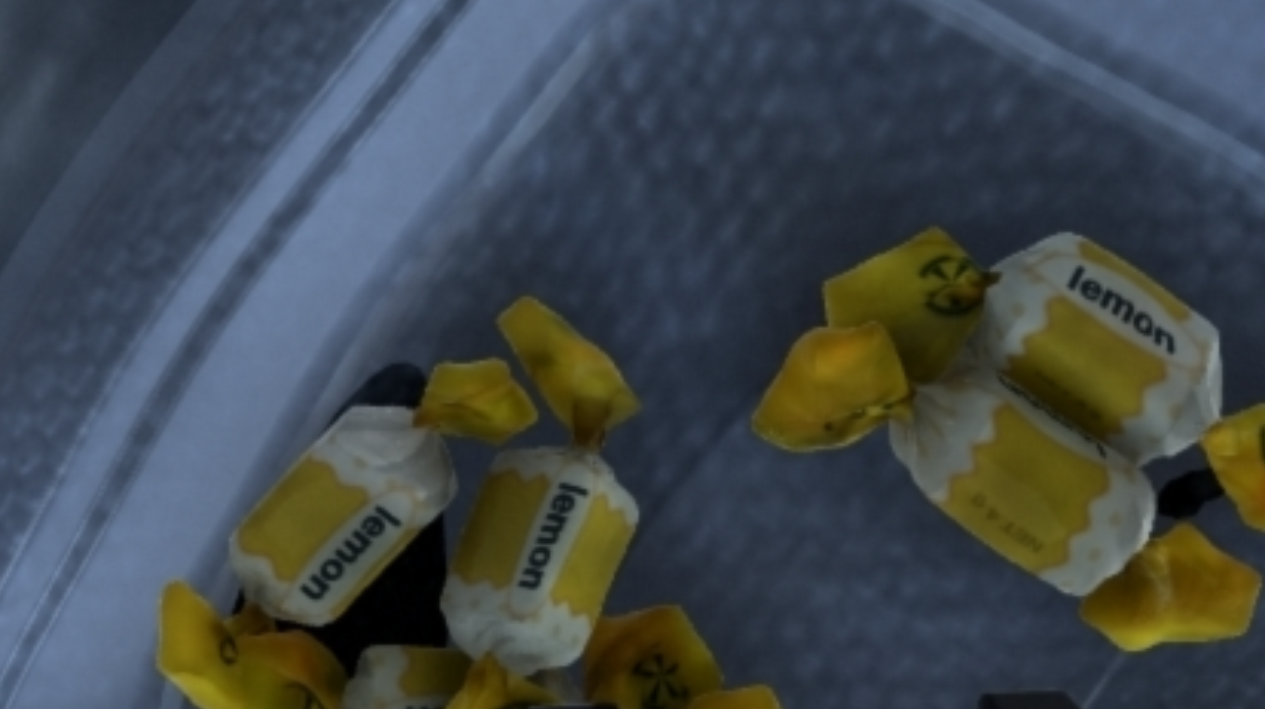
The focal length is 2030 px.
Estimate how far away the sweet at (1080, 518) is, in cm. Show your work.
Real span ≈ 5.6 cm
Endpoints: (791, 349), (1249, 617)
Span in pixels = √((1249 − 791)² + (617 − 349)²) = 531 px
Depth = focal length × real span / span in pixels = 2030 × 5.6 / 531 = 21.4 cm
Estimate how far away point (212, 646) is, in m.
0.219
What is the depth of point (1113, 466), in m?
0.202
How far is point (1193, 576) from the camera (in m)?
0.209
